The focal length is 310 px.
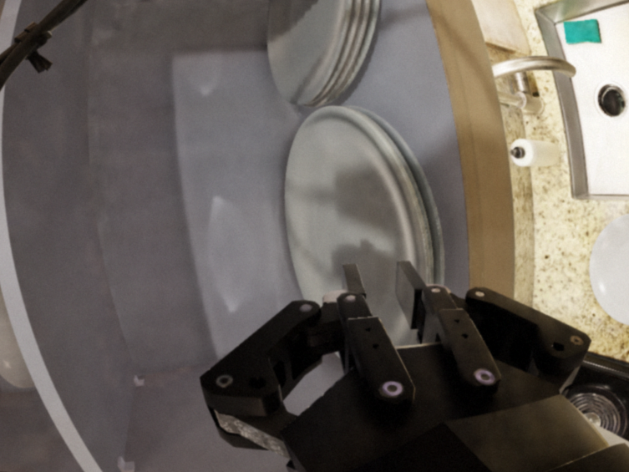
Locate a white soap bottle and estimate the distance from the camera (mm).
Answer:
[538,156], 544 mm

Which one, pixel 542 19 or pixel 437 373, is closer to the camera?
pixel 437 373

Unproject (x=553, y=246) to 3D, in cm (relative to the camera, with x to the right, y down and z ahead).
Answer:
(63.5, 2.9, 66.1)

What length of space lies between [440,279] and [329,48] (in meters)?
0.219

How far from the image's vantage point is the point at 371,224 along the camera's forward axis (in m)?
0.264

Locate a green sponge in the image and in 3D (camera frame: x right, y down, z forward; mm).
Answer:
[589,27], at (744, -564, 471)

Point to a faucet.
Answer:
(535, 107)

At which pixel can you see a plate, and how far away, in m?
(294, 43), 0.327 m

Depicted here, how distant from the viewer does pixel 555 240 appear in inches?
25.65

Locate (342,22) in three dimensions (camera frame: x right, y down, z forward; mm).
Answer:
(22, -169, 208)

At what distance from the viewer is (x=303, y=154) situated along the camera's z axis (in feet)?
1.112

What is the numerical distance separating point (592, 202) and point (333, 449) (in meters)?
0.825

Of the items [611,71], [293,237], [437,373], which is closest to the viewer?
[437,373]

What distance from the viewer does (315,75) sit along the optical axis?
0.926 ft

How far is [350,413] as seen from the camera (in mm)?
72

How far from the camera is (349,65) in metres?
0.241

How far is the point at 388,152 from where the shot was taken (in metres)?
0.195

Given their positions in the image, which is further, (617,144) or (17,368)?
(617,144)

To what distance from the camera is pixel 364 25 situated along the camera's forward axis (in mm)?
210

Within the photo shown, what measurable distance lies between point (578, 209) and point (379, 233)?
2.238ft

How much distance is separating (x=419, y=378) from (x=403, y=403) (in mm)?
17
